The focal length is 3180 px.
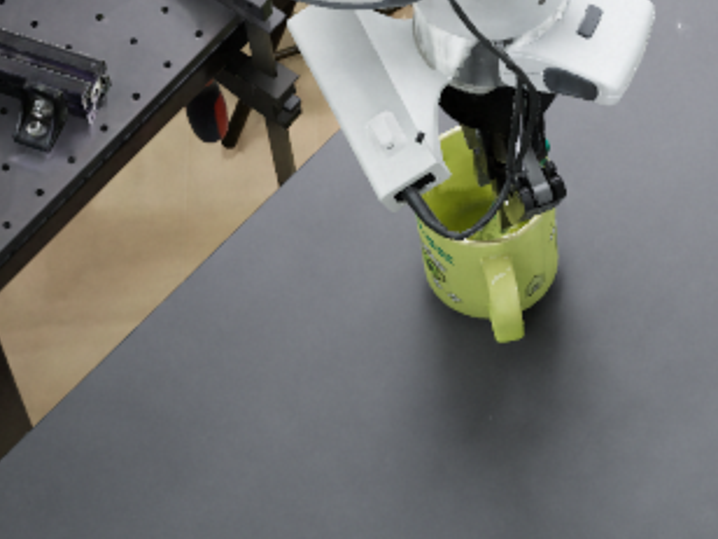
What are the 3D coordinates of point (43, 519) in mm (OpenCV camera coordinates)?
(-193, 152, 1937)

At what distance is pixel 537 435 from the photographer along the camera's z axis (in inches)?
76.20

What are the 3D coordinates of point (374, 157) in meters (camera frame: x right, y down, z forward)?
(0.008, -0.061, 1.738)

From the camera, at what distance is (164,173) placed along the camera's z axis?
9.635 feet

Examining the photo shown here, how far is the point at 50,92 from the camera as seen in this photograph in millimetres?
2006

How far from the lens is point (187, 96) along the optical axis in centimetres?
206.3

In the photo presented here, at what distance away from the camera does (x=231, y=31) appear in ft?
6.773

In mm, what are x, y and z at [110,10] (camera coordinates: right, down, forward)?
(-161, -168, 2069)

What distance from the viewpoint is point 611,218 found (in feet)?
6.581

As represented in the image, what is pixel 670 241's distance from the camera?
1.994m

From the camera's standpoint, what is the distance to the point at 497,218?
6.270 ft

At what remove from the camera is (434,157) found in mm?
1725

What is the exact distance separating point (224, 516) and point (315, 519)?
0.183 ft
